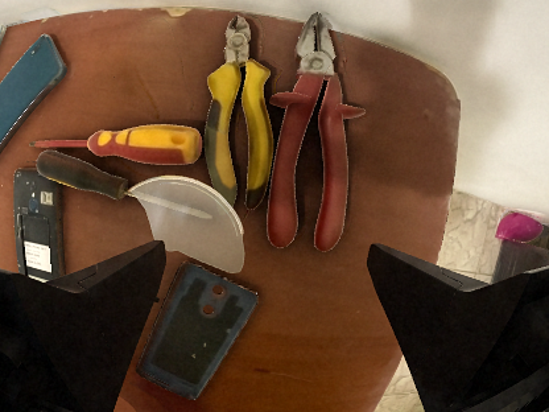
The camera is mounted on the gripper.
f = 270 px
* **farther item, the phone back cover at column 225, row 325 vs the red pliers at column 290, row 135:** the phone back cover
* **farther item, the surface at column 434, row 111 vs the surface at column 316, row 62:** the surface at column 434, row 111
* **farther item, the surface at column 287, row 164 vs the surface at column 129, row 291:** the surface at column 287, row 164
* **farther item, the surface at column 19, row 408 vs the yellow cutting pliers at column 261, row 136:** the yellow cutting pliers at column 261, row 136
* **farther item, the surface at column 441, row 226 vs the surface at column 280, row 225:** the surface at column 441, row 226
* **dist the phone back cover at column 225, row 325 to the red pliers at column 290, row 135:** 16.4cm
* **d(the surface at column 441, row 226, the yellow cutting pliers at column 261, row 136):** 18.4cm
